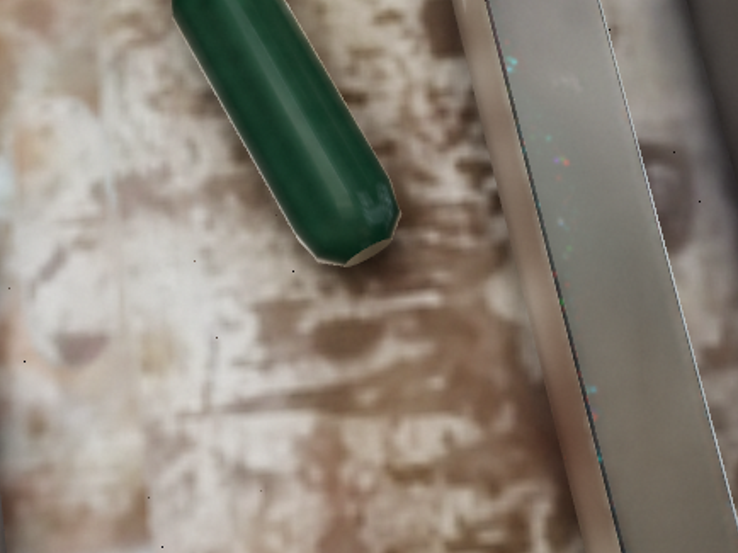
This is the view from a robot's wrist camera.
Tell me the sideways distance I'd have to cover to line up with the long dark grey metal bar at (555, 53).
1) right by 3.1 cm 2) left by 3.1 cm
1
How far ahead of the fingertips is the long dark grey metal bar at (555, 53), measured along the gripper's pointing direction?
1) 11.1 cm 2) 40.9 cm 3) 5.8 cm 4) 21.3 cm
3
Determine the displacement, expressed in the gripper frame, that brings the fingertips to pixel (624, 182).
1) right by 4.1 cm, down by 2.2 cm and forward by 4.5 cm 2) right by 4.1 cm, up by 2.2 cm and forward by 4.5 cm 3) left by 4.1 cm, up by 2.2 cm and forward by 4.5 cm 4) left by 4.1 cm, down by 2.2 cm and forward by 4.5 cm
1
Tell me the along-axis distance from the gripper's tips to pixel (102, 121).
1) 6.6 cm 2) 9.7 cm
2
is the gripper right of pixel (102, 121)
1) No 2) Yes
2
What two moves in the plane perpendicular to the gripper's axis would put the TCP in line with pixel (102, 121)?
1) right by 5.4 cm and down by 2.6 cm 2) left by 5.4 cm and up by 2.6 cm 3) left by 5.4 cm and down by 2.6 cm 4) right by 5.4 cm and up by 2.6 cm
3
